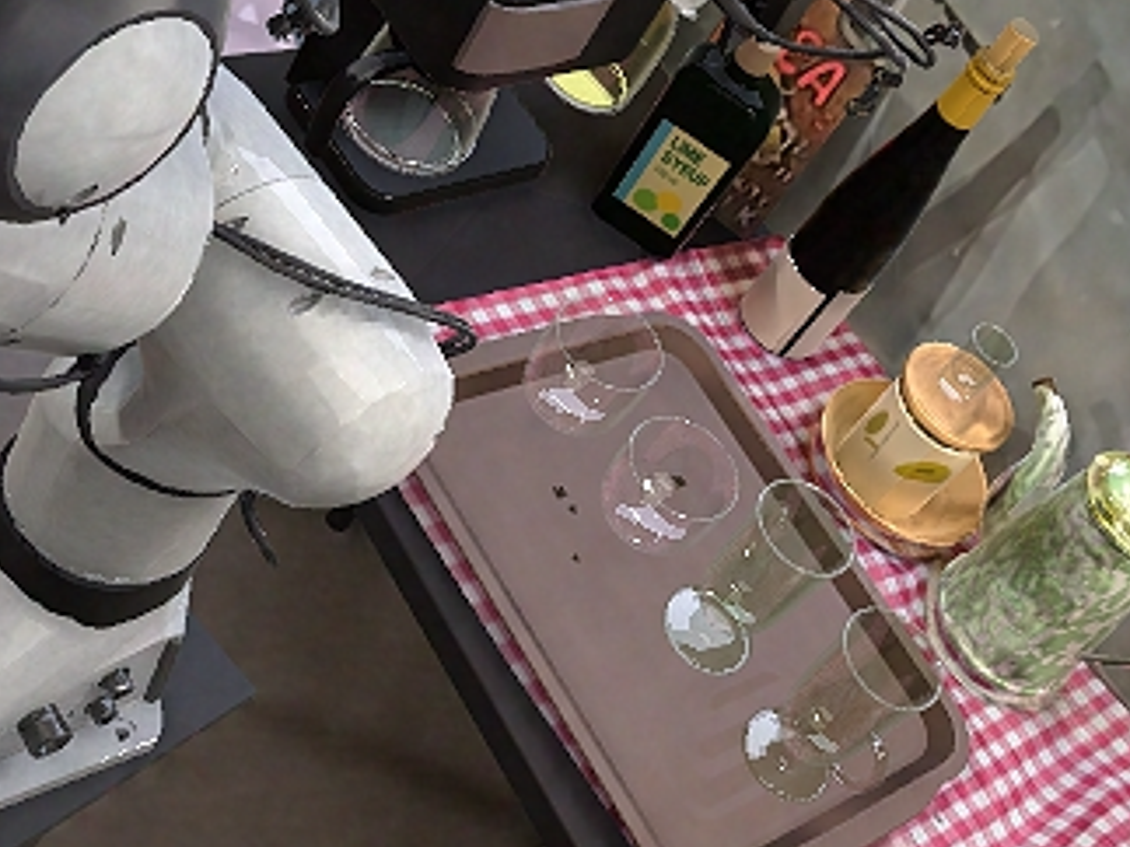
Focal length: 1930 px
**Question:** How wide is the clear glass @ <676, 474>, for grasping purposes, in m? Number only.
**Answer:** 0.10

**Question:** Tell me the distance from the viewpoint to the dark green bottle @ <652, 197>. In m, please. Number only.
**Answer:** 1.52

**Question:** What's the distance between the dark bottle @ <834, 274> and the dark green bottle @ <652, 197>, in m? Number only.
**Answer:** 0.16

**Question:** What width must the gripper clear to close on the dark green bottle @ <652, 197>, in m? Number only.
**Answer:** 0.08

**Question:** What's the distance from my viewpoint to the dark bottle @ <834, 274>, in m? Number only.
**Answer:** 1.49

